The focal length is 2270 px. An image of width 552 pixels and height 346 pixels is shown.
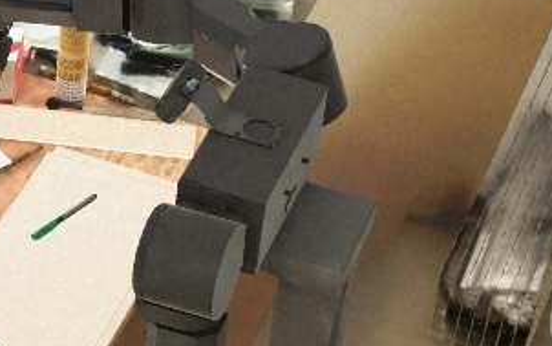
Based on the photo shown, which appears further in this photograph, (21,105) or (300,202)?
(21,105)

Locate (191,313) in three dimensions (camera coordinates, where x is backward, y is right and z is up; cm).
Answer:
(-272.2, -10.2, -16.9)

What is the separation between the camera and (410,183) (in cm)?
501.2

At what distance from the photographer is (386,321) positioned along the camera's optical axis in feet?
15.283

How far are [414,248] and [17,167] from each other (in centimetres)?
153.5

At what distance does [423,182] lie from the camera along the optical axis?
5.022 m

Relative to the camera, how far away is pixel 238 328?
179.88 inches

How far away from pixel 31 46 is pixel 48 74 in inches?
3.79

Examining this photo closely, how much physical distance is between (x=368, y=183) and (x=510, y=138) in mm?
344

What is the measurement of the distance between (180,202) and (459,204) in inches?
89.51

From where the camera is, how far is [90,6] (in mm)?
3291

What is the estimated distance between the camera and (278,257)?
2836 millimetres

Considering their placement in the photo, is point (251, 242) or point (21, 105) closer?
point (251, 242)

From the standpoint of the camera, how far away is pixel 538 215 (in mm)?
4642

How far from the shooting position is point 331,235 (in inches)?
113.11

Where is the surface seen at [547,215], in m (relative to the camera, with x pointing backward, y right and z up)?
(-4.642, 0.551, -0.086)
